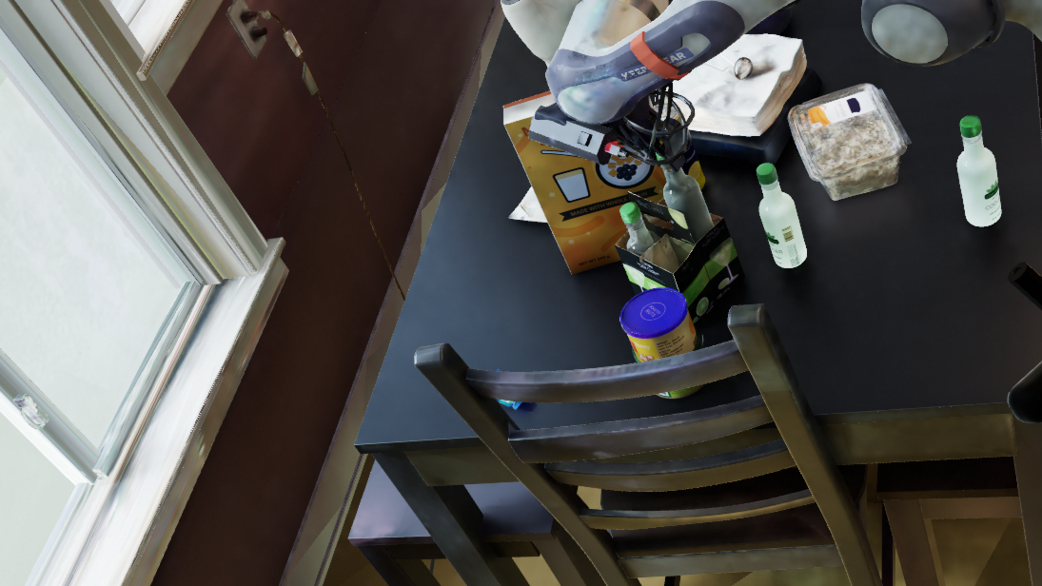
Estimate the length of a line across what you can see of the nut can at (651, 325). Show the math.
Real size ≈ 8.5 cm
Edge pixels: (627, 333), (689, 314)
Size in pixels = √((689 - 627)² + (333 - 314)²) = 65 px
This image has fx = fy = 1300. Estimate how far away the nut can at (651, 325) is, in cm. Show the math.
Depth = focal length × real size / size in pixels = 1300 × 8.5 / 65 = 170.0 cm
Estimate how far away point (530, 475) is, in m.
1.722
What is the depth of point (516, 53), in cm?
239.7
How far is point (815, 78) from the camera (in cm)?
204.3
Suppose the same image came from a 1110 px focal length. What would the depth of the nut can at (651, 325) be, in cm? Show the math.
Depth = focal length × real size / size in pixels = 1110 × 8.5 / 65 = 145.2 cm
